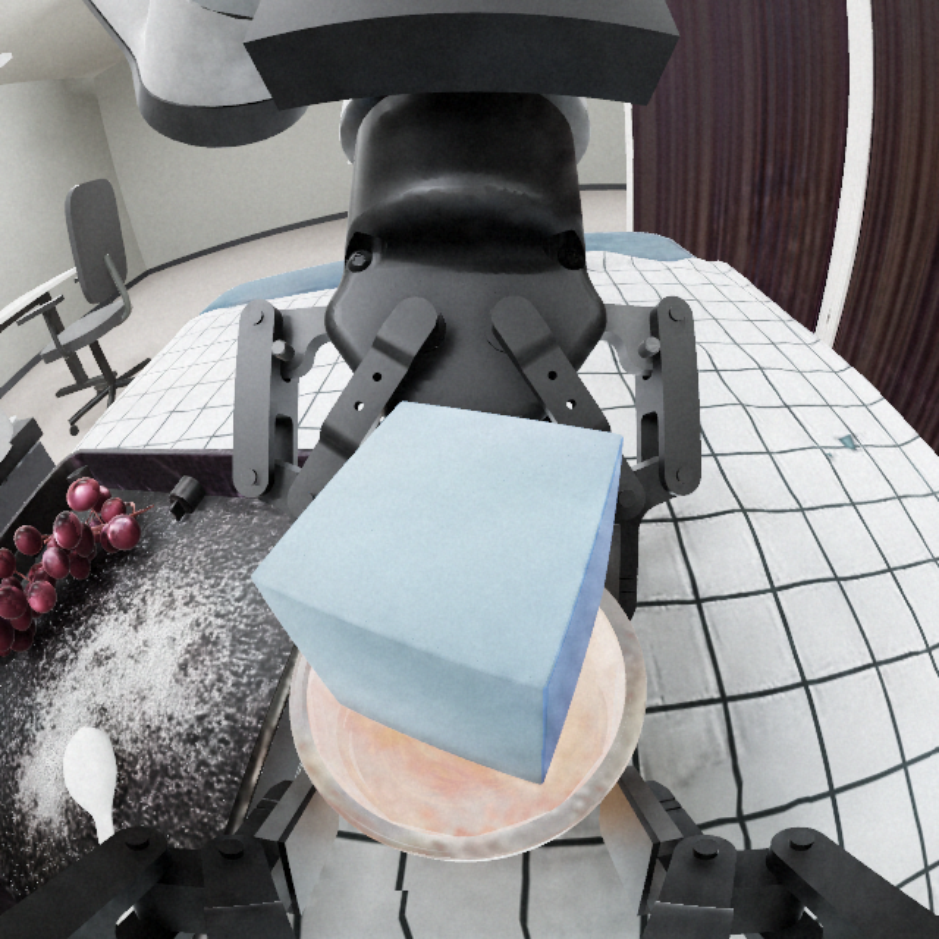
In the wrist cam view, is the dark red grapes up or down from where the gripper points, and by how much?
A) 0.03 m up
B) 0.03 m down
A)

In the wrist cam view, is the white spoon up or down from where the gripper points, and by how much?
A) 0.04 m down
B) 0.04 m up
A)

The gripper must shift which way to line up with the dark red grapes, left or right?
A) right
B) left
B)

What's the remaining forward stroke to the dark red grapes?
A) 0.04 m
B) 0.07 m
B)

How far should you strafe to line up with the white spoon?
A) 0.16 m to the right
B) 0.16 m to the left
B)

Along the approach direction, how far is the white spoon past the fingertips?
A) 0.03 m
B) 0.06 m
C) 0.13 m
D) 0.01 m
A)

